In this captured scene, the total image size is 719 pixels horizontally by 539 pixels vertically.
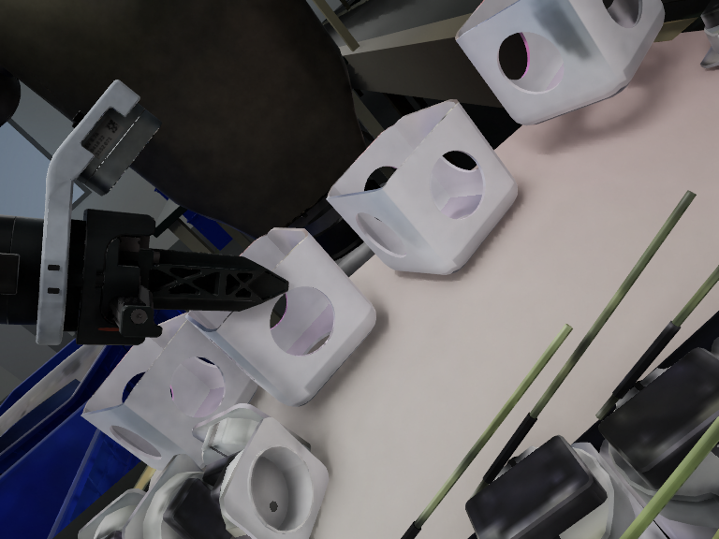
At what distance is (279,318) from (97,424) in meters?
1.627

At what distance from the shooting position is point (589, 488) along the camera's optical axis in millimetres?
161

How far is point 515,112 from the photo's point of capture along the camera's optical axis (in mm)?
361

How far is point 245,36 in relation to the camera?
16.49 inches

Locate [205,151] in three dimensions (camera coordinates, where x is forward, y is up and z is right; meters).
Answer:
(0.451, 0.091, -0.119)

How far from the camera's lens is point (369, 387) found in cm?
32.9

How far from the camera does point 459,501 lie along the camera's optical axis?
0.227 m

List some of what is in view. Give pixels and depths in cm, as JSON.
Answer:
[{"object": "white housing", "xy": [317, 300], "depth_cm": 41.7}, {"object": "wired insert", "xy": [509, 505], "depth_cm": 17.2}]

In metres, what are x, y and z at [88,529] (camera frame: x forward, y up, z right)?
(0.325, -0.144, -0.150)

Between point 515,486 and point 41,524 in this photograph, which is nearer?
point 515,486

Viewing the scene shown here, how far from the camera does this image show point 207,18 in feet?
1.315

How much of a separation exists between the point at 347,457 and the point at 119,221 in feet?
0.519

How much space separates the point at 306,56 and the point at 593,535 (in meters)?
0.387

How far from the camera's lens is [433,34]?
0.998 metres

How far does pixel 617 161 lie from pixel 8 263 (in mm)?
303

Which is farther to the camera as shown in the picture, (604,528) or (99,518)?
(99,518)

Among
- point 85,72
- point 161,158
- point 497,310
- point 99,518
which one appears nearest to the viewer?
point 497,310

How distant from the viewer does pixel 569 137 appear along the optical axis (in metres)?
0.386
